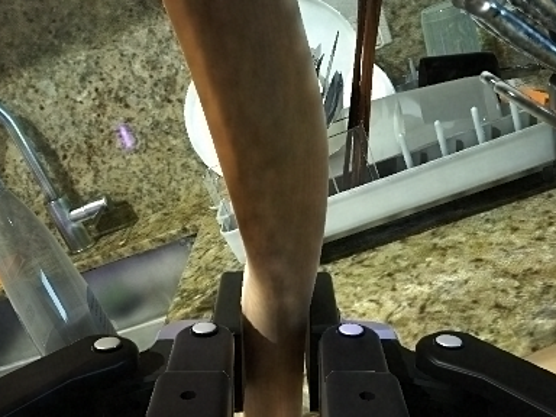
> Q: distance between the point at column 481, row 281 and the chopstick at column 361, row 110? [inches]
Around 8.2 inches.
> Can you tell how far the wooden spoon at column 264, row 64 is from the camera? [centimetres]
It's about 9.3 centimetres away.
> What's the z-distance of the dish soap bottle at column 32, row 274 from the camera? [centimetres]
It's about 48.2 centimetres away.
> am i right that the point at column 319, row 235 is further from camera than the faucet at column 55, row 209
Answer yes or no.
no
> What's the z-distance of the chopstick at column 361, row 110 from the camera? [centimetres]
Roughly 61.3 centimetres.
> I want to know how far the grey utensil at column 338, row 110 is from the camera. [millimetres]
Estimated at 583 millimetres.
